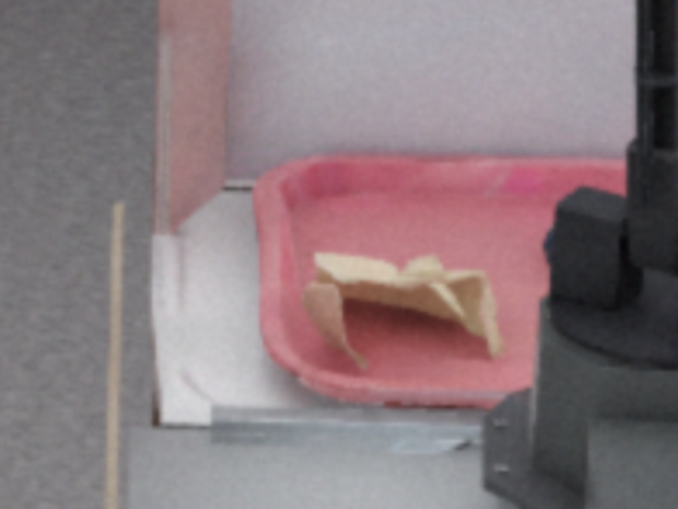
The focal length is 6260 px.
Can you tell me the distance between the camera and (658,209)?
2803 millimetres

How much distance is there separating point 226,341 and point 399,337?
0.08 metres

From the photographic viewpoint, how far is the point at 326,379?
9.690ft

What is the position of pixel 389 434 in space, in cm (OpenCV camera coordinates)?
(2.4, 8.4, 293.7)

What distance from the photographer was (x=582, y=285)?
284.1 cm

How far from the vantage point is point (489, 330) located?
118.74 inches

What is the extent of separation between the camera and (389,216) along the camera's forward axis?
10.444 ft

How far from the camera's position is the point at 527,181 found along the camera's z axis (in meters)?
3.21

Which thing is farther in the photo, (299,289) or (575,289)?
(299,289)

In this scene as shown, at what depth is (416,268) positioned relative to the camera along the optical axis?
3.12 metres

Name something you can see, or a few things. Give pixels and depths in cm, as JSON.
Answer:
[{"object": "yellow cloth", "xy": [406, 285], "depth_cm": 299.8}]

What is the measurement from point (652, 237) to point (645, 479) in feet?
0.41

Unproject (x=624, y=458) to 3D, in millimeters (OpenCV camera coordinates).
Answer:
(126, 90, 2769)

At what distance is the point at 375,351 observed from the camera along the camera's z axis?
302.3cm

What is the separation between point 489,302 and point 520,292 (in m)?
0.08

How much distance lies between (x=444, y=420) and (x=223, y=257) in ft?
0.78

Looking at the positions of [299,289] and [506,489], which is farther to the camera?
[299,289]
